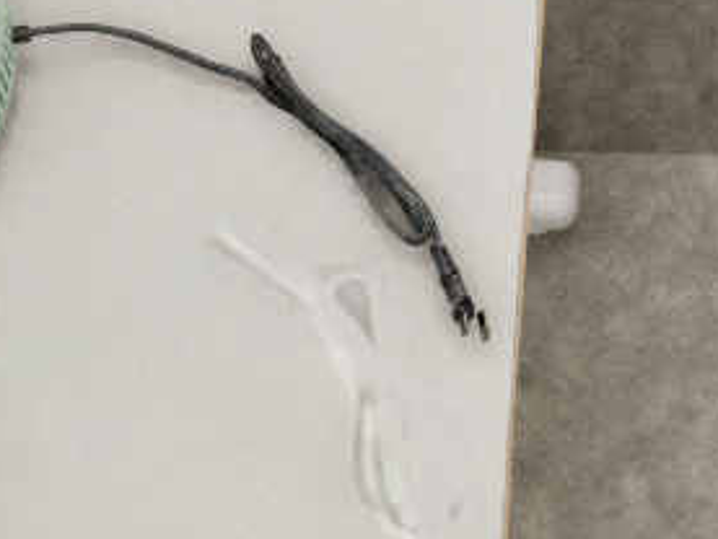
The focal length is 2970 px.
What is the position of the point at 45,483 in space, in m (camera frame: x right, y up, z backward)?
(-0.158, -0.108, -1.513)

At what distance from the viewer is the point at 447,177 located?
5.135ft

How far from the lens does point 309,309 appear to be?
1540 millimetres

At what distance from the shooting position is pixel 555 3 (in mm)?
2499

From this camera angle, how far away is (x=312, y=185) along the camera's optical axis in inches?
61.86

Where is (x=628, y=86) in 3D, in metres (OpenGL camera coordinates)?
(0.224, 0.152, -2.457)

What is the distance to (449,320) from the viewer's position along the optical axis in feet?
5.017

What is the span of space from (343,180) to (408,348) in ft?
0.344

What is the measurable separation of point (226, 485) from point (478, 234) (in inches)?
7.35

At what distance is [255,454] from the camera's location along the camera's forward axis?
1.508 meters

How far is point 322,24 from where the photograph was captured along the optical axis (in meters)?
1.614

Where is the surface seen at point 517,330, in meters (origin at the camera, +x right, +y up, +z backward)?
(0.081, -0.031, -1.525)

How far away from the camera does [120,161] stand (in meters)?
1.589

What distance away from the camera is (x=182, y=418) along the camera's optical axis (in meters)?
1.520
